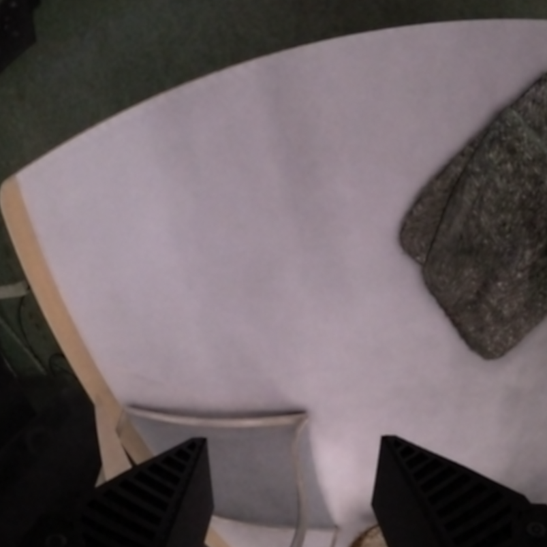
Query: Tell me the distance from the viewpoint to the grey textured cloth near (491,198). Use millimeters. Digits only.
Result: 170
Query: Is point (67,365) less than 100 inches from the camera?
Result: Yes.
